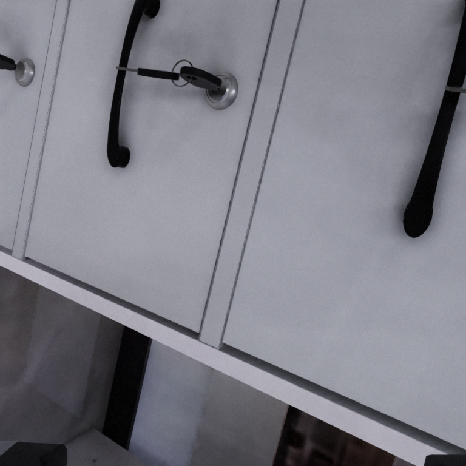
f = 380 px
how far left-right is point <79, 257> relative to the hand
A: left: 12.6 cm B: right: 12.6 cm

A

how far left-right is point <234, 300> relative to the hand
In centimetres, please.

left: 0.8 cm

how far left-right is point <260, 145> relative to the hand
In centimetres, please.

right: 0.8 cm

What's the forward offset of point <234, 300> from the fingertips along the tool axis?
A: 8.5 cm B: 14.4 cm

B

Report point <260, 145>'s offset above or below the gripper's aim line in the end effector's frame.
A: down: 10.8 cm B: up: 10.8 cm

B

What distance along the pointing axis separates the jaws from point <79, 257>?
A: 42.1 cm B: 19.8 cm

B

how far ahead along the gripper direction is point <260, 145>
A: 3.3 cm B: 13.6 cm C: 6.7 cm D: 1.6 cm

B

